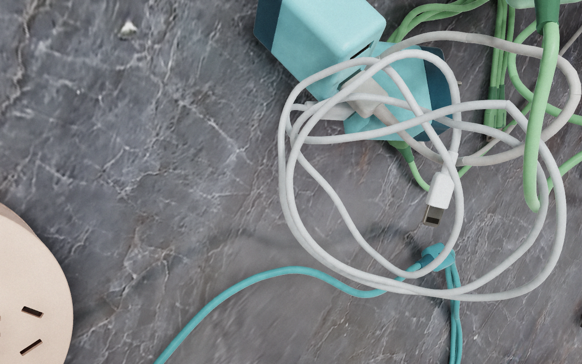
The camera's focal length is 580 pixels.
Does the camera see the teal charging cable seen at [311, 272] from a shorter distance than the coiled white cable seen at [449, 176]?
no
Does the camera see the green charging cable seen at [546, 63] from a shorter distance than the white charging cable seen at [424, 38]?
yes
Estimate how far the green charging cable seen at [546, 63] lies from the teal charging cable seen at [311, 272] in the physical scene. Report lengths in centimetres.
I get 16.2 centimetres.
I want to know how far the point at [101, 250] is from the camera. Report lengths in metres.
Roughly 0.251 metres from the viewpoint.
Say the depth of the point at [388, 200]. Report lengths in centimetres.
Close to 34.9 centimetres.
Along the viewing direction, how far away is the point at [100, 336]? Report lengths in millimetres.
Close to 260 millimetres.
